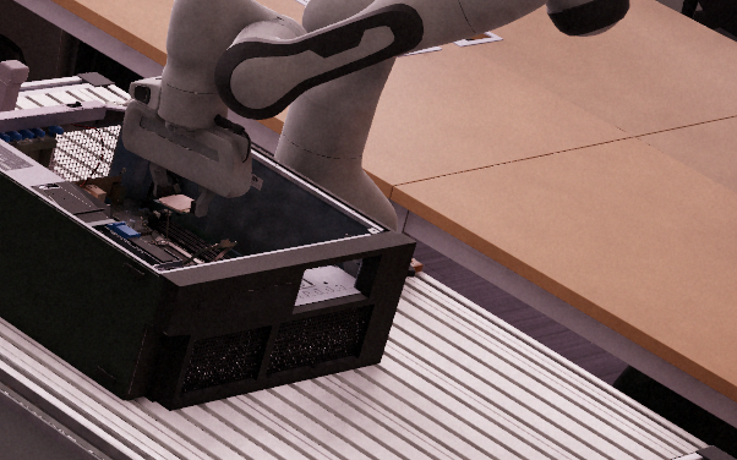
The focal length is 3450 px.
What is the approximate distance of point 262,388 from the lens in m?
4.15

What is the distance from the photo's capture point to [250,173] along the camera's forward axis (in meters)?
4.29

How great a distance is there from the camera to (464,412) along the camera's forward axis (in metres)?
4.25

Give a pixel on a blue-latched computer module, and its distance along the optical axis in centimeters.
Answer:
[164,258], 401.9 centimeters

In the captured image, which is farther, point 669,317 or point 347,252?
point 669,317

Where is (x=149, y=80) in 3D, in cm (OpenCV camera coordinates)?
(-27.5, -18.9, 434.5)

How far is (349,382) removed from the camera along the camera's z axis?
4.24 m

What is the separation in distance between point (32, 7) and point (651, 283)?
1.20 metres

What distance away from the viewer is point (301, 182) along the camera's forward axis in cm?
433.4

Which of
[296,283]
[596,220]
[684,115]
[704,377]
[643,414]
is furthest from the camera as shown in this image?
[684,115]

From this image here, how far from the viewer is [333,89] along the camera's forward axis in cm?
445.4

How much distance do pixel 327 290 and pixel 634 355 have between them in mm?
804

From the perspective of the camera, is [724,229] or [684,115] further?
[684,115]

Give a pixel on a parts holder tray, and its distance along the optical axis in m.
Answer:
(9, 81), 4.507 m

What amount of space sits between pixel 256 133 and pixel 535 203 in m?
0.45

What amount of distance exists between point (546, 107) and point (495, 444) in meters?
1.48

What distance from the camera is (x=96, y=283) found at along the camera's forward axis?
13.199 ft

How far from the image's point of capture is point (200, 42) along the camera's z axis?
4.25 m

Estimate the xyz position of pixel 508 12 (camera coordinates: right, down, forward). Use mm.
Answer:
(169, -263, 4175)
